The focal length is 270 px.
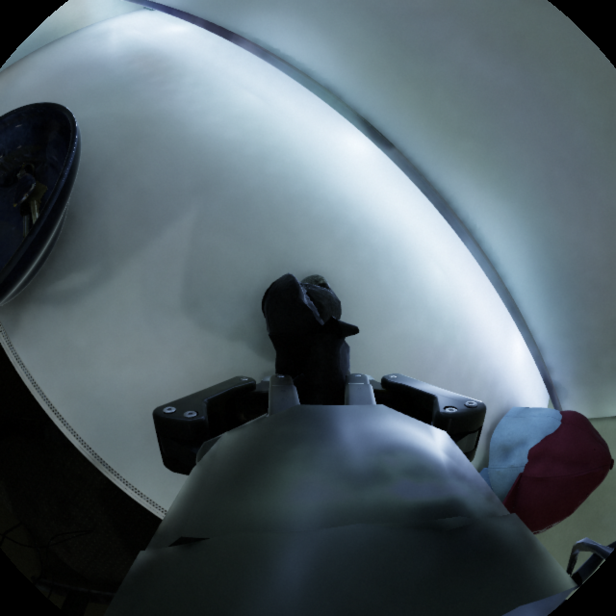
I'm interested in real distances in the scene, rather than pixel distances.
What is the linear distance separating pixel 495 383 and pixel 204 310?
0.38 metres

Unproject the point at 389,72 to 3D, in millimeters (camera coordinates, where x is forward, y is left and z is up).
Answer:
(179, -78, 225)

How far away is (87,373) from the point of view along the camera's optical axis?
5.56 inches

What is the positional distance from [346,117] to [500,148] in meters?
0.16

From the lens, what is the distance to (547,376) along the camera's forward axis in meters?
0.30

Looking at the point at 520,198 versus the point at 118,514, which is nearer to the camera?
the point at 520,198

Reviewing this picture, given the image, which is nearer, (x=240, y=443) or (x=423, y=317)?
(x=240, y=443)

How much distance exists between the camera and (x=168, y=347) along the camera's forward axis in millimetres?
171

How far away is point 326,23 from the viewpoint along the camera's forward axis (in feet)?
0.53

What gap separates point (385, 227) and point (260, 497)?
29.0cm

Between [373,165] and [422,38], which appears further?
[373,165]

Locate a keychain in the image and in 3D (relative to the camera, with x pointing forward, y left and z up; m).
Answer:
(31, 196), at (0.123, 0.229, 0.092)

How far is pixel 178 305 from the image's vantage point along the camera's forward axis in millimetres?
180

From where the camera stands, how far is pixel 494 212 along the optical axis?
223 mm

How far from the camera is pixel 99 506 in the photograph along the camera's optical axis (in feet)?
1.87

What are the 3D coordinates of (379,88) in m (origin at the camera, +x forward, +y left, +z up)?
(0.198, -0.071, 0.219)

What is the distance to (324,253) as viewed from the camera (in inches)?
9.40

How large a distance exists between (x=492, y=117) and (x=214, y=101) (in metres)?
0.29
